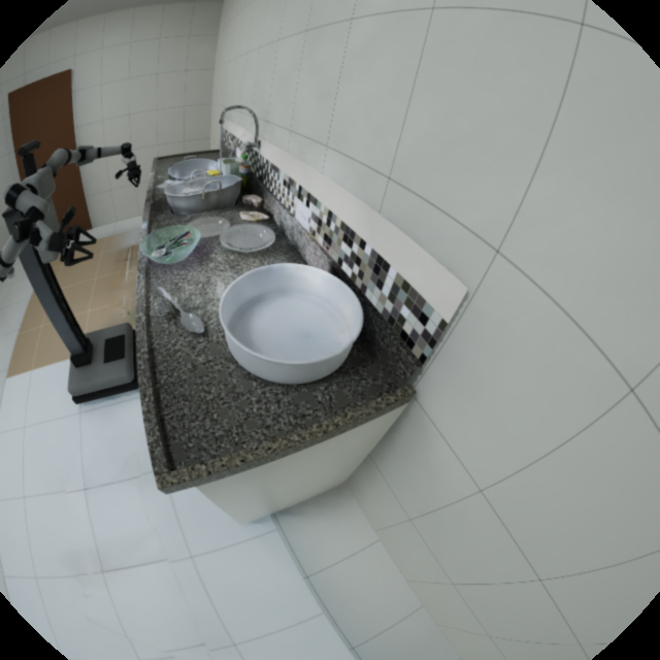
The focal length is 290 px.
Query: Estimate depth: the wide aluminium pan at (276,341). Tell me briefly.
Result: 78 cm from the camera.
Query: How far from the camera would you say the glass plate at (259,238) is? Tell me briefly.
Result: The camera is 113 cm from the glass plate at (259,238).
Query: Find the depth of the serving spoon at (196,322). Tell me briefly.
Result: Approximately 77 cm.
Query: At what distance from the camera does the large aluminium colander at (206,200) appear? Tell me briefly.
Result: I'd estimate 122 cm.
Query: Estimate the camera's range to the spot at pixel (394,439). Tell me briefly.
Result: Roughly 88 cm from the viewpoint.
